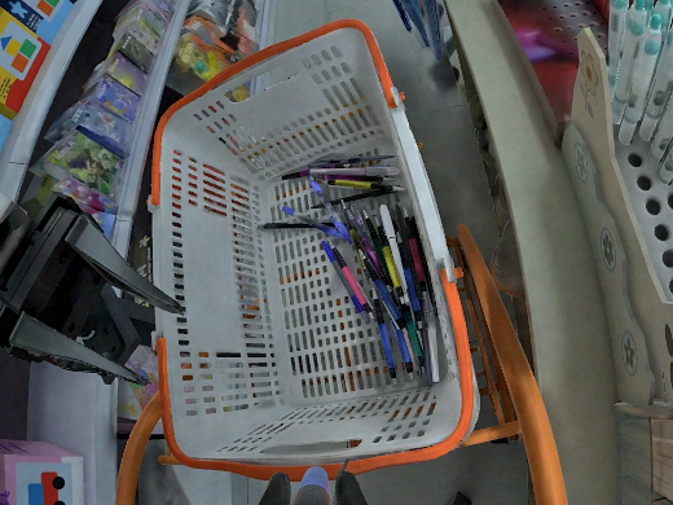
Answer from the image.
The surface at [372, 193] is at a depth of 61.6 cm.
Relative to the beige rectangular blocks located at [659, 427], the white basket located at [207, 277] is further back by 35.7 cm.
The surface at [474, 415] lies at roughly 30.3 cm from the camera.
Going straight from the beige rectangular blocks located at [659, 427] to the surface at [664, 82] covers 21.7 cm.
In camera coordinates, the surface at [636, 238] has a depth of 22.6 cm.
